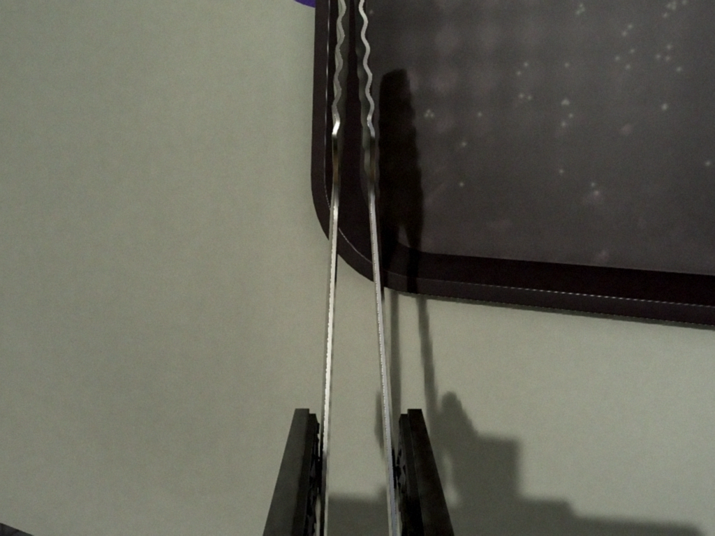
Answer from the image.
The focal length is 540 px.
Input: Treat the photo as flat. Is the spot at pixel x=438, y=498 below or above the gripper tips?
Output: Below.
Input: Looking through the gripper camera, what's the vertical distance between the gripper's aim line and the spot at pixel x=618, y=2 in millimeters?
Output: 123 mm up.
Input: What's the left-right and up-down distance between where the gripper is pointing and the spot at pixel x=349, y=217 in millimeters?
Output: 4 mm left, 37 mm up.
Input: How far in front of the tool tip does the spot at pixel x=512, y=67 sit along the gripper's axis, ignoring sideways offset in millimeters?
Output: Roughly 107 mm.
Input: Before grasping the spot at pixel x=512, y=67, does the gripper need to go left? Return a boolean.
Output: False
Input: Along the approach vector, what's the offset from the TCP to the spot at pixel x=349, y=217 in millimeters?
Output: Roughly 105 mm.
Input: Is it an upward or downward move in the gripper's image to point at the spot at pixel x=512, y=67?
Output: Up.
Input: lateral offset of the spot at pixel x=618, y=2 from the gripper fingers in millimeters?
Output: 98 mm right.
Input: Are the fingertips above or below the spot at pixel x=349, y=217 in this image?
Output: Below.
